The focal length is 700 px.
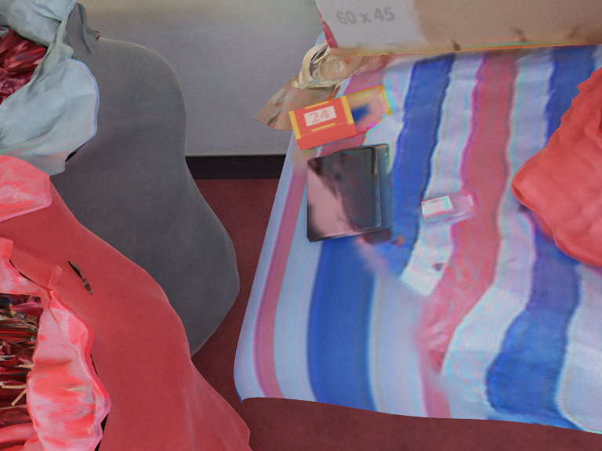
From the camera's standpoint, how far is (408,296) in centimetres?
86.4

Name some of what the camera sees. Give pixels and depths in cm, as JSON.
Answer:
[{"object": "small red yellow box", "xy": [320, 120], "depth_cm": 102.7}, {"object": "small rectangular block", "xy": [446, 208], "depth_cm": 90.2}, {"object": "dark flat case", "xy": [354, 187], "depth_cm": 96.7}]

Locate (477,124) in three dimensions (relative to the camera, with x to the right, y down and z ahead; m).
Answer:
(0.252, -0.145, 0.995)

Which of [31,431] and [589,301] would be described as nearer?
[31,431]

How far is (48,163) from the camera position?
862mm

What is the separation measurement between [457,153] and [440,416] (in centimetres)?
35.7

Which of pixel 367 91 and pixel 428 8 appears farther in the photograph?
pixel 367 91

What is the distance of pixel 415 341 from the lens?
83.8 centimetres

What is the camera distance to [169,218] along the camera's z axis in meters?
1.166

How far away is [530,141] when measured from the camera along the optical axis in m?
0.954

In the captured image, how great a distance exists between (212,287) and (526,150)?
655 millimetres

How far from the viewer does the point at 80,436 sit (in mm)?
667

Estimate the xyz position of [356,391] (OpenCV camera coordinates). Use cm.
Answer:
(7.0, 21.0, 88.3)

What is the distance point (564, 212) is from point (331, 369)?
0.343m

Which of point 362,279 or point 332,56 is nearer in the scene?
point 362,279

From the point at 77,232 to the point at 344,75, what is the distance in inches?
19.61

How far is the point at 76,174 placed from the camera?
1048 mm

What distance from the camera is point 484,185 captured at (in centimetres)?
93.1
